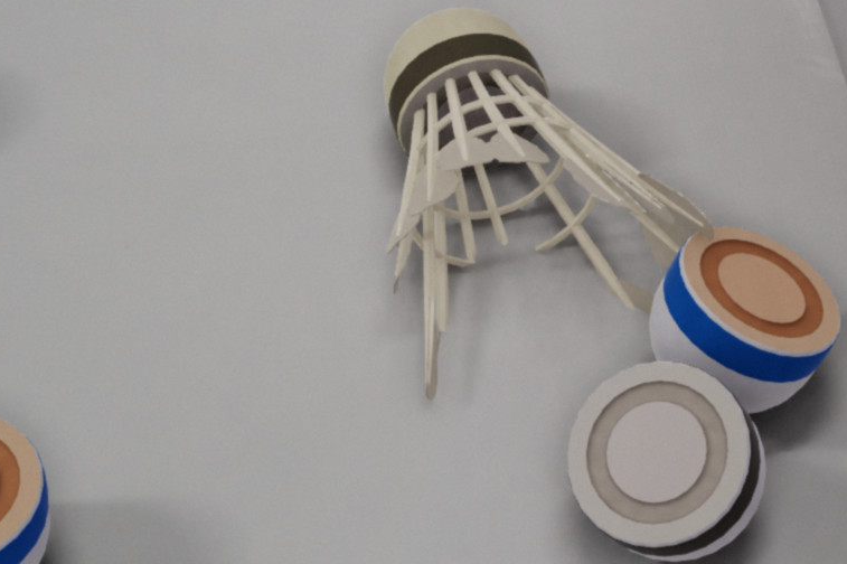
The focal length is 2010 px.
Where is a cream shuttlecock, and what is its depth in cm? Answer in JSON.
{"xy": [481, 101], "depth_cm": 32.1}
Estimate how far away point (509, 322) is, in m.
0.32
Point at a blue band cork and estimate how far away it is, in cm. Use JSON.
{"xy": [789, 323], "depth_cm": 29.7}
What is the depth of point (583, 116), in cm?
35.8
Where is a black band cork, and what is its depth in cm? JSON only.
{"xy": [642, 447], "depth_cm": 28.1}
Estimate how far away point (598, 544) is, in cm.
29.5
